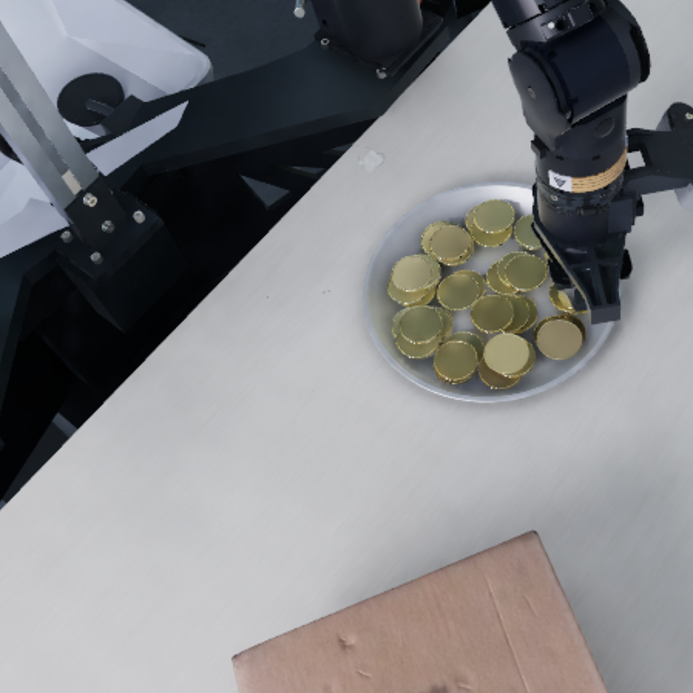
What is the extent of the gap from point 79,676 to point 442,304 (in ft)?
1.231

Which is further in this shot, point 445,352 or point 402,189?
point 402,189

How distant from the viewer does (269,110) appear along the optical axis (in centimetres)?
93.9

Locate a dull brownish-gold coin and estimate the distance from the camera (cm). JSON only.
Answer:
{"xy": [553, 335], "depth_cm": 78.7}

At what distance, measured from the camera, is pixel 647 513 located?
720 mm

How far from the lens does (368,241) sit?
875mm

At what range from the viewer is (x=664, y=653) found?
67.6 centimetres

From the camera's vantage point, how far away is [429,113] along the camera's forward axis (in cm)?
92.9

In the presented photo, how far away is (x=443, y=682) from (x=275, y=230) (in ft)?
1.427

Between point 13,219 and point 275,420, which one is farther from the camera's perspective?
point 13,219

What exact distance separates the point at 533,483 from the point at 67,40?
2.316ft

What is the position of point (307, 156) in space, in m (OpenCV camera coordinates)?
(-0.039, -0.194, 1.059)

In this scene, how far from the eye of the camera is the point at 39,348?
1111 millimetres

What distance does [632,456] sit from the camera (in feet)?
2.432

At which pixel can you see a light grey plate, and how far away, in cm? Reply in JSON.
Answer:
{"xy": [409, 226], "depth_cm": 85.9}

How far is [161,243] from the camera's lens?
938mm

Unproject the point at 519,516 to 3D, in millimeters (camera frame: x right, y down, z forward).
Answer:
(121, 118, 738)

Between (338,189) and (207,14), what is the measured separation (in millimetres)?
1394

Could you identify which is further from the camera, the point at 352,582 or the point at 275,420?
the point at 275,420
